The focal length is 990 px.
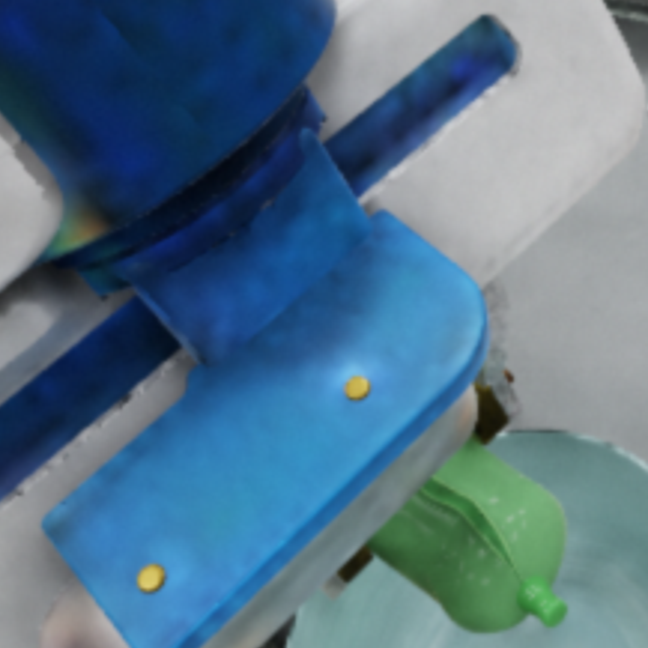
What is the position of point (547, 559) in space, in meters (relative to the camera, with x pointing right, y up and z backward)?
(0.050, -0.053, -0.220)

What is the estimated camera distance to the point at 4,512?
7.37 inches

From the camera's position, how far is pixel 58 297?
6.86 inches

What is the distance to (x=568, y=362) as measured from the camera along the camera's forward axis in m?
0.393

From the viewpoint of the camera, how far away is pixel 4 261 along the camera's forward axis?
152mm

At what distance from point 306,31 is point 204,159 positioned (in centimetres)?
2.9

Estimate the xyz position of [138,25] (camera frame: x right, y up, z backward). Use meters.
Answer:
(-0.025, 0.042, -0.142)

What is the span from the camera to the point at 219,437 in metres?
0.179

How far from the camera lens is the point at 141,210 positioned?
0.154m

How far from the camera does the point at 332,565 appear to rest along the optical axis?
0.187 metres

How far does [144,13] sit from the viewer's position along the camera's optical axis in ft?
0.466

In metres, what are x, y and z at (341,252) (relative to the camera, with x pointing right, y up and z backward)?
(0.004, 0.014, -0.190)

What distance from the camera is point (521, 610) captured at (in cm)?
21.7
